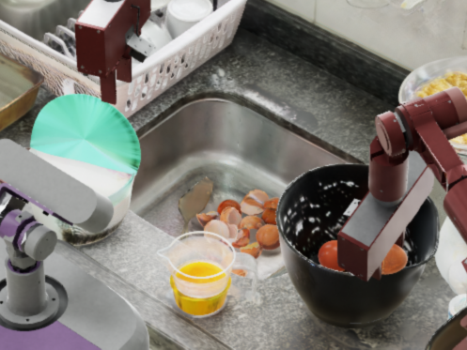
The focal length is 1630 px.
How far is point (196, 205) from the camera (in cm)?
274.1
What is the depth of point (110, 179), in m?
2.462
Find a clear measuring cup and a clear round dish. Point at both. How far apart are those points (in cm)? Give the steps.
Clear measuring cup: pixel (183, 249), depth ≈ 236.3 cm
Clear round dish: pixel (436, 72), depth ≈ 245.1 cm
Difference in the image plane ≈ 45.8 cm
Depth difference = 245.1 - 236.3 = 8.8 cm
Straight-line distance = sqrt(difference in the image plane^2 + depth difference^2) = sqrt(45.8^2 + 8.8^2) = 46.6 cm
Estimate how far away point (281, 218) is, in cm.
230.6
